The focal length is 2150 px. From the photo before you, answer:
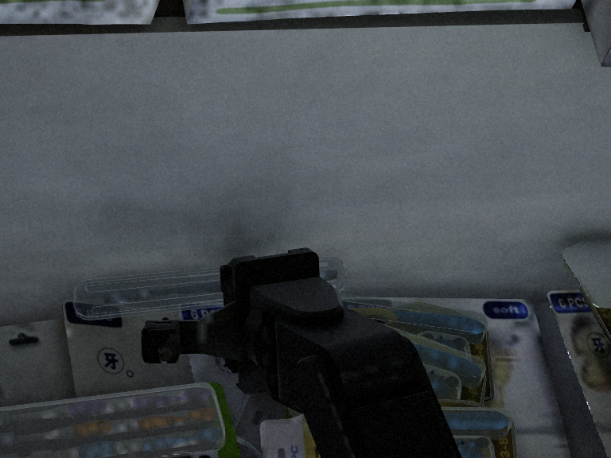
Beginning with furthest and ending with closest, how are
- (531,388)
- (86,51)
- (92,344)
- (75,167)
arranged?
1. (531,388)
2. (92,344)
3. (75,167)
4. (86,51)

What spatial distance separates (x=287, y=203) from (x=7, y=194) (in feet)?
0.70

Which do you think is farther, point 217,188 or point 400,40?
point 217,188

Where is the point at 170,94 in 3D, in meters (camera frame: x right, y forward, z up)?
(-0.090, 1.434, 0.090)

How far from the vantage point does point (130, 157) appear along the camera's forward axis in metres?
1.50

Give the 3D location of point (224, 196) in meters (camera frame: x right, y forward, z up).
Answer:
(-0.059, 1.575, 0.024)

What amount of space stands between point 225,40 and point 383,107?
158 mm

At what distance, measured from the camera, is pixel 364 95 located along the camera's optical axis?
4.851 ft

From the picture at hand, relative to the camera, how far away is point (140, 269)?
1658 millimetres

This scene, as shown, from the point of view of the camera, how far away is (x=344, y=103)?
1.49 m

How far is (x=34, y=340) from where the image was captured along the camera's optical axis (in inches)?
64.73

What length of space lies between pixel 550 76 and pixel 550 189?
0.17m

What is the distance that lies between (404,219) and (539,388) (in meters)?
0.21

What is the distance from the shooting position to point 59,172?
1.50 m

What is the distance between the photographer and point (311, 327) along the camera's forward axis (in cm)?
147.6

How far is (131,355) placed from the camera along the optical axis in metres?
1.66
